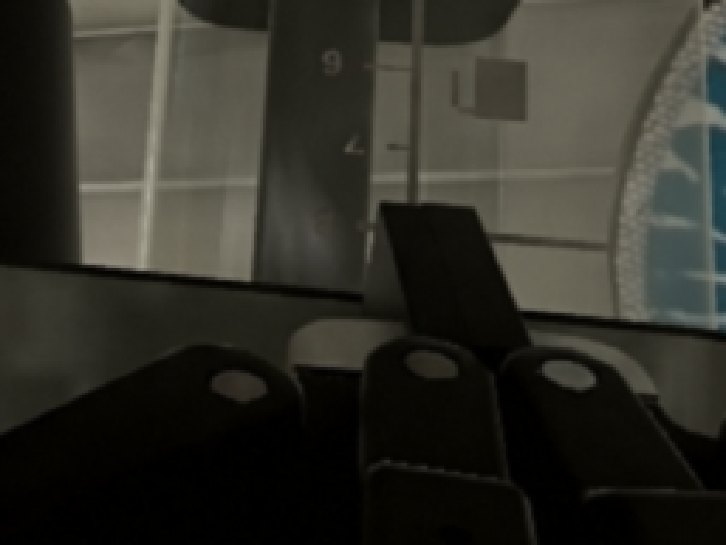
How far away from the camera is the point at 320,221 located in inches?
8.02

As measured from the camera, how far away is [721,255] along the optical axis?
651mm

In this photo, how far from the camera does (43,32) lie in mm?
266

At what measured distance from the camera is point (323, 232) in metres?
0.203

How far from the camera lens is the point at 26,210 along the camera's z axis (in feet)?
0.815

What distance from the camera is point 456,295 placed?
0.145m

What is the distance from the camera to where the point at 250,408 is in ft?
0.379

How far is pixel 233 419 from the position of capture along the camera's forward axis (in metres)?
0.113

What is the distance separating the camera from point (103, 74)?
84.7 cm

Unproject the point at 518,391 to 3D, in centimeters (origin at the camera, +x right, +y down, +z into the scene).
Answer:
(1.3, 1.0, 12.5)
